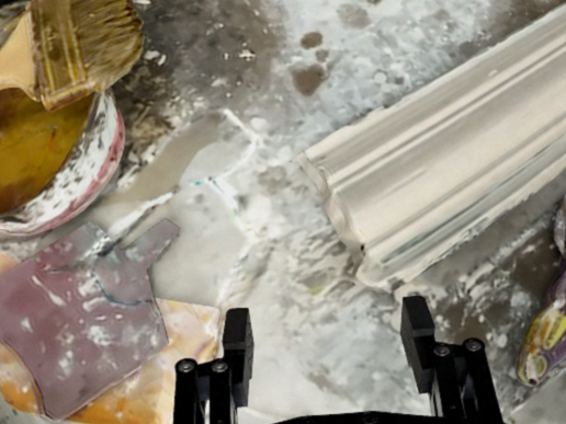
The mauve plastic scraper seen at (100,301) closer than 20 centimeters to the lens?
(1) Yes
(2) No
2
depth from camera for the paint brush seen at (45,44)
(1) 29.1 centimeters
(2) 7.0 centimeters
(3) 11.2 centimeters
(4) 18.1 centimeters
1
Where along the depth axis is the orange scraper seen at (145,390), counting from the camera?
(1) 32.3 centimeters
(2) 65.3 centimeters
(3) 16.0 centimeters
1
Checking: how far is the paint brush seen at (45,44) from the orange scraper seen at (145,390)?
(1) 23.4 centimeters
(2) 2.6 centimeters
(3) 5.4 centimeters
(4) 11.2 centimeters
1
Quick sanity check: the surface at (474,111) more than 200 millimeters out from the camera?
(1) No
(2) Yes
2
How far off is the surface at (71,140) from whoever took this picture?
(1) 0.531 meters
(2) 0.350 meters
2
